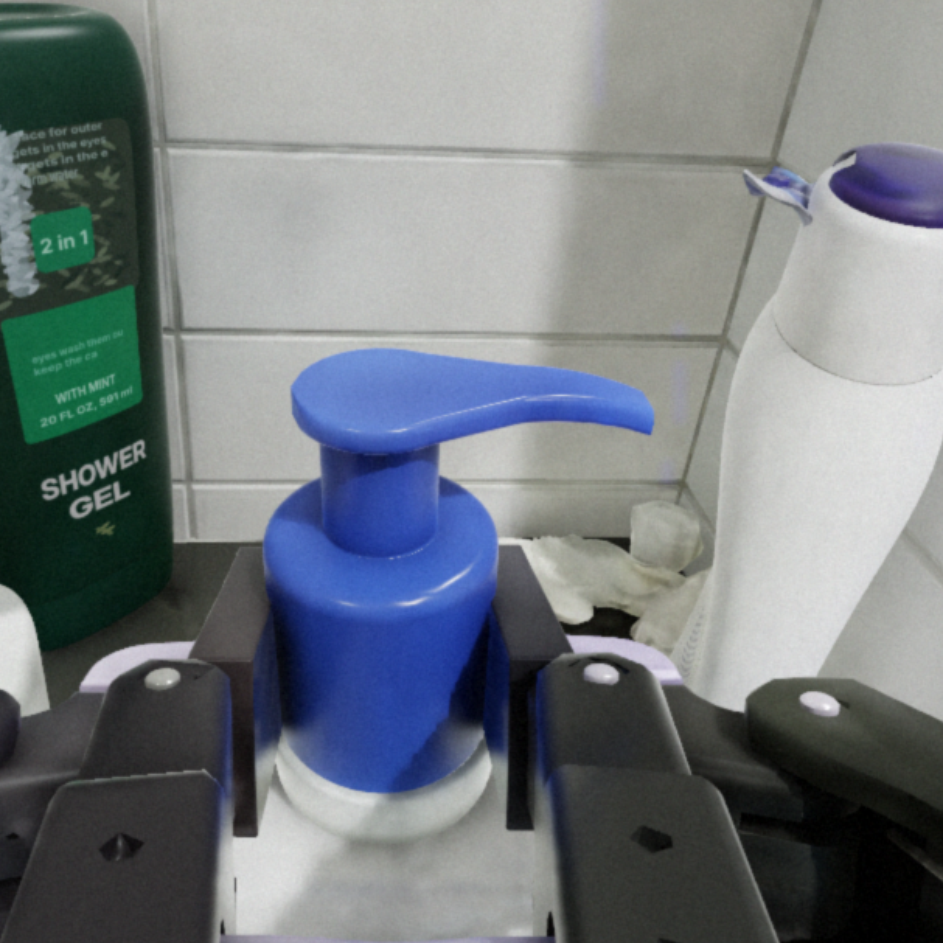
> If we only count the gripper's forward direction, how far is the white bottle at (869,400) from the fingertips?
2.7 cm
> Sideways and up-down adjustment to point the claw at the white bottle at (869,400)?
Right: 8.4 cm; up: 2.7 cm
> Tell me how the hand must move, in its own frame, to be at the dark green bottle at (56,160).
Left: 9.3 cm; up: 7.7 cm; forward: 13.8 cm
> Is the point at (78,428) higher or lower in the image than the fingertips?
Higher
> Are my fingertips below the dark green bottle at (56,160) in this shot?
Yes
